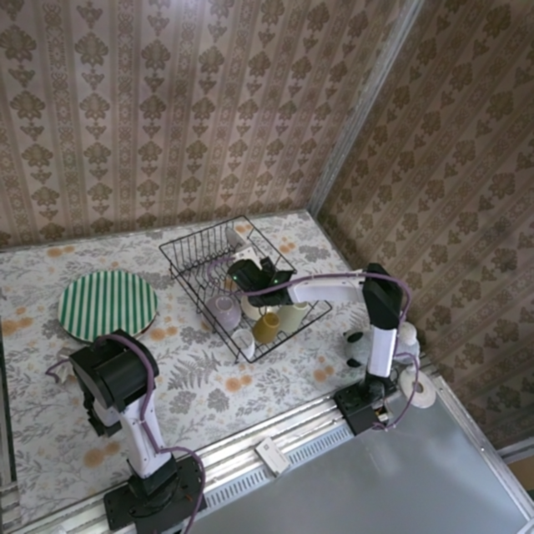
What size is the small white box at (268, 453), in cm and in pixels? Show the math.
True span ≈ 7.9 cm
Opposite edges: (260, 443), (282, 470)
Span in pixels = √((282 − 260)² + (470 − 443)²) = 35 px
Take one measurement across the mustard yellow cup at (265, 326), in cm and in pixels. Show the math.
True span ≈ 7.3 cm
Opposite edges: (258, 319), (276, 336)
Span in pixels = √((276 − 258)² + (336 − 319)²) = 25 px
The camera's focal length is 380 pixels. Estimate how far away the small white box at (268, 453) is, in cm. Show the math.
Distance = focal length × true span / span in pixels = 380 × 7.9 / 35 = 85.8 cm
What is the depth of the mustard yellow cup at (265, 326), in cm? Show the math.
Distance = focal length × true span / span in pixels = 380 × 7.3 / 25 = 111.0 cm
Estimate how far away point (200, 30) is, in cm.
89.4
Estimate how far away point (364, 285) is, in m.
0.789
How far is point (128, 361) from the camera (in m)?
0.574
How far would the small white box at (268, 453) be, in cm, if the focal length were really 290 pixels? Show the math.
Distance = focal length × true span / span in pixels = 290 × 7.9 / 35 = 65.5 cm
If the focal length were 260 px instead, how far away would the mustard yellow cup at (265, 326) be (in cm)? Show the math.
Distance = focal length × true span / span in pixels = 260 × 7.3 / 25 = 75.9 cm
